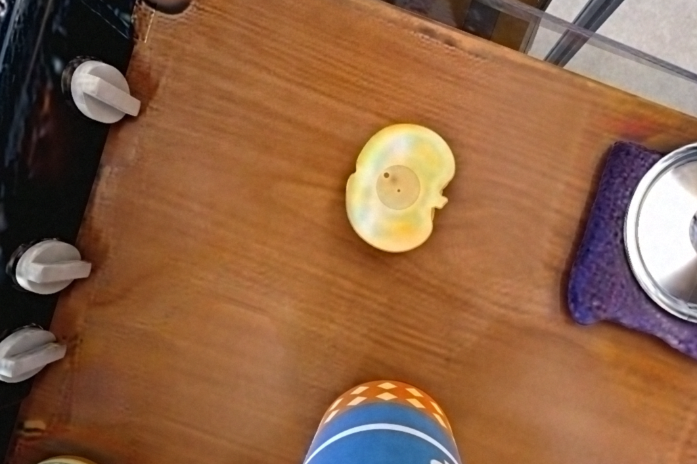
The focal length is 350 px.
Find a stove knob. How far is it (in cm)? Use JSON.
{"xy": [39, 260], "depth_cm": 17.0}
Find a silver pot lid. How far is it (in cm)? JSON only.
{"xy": [693, 243], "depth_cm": 18.3}
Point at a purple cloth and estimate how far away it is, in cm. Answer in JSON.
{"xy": [606, 299], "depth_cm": 18.7}
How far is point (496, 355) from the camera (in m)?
0.201
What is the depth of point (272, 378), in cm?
20.1
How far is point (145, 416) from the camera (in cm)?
20.1
